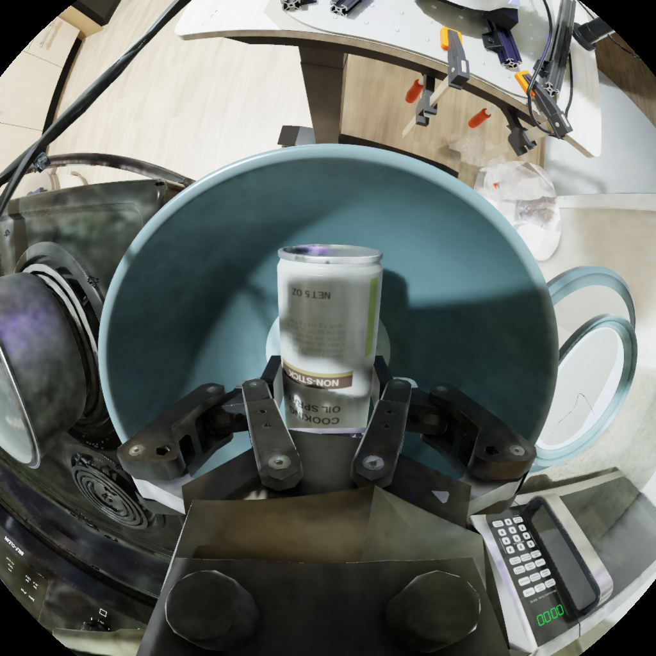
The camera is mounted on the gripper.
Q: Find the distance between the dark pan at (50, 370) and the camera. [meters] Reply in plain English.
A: About 0.159 metres.
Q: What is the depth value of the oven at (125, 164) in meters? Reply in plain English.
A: It's about 0.218 metres away.
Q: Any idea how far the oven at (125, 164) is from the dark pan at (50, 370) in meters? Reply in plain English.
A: That's roughly 0.222 metres.
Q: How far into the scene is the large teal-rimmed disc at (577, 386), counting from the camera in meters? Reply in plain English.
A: Looks like 0.253 metres.
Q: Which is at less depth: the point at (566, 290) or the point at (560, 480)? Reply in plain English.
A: The nearer one is the point at (566, 290).
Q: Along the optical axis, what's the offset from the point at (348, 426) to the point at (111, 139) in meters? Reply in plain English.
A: 0.722 metres behind.
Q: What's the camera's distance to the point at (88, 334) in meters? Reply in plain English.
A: It's roughly 0.203 metres from the lens.
